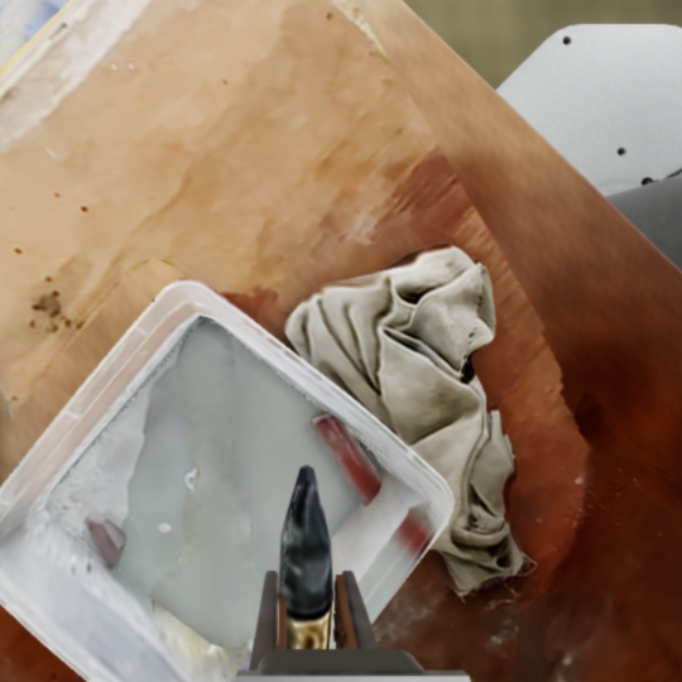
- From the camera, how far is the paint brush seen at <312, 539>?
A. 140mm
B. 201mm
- A
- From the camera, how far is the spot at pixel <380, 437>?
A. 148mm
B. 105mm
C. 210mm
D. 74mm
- C
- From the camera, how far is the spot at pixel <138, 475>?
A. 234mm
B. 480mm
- A
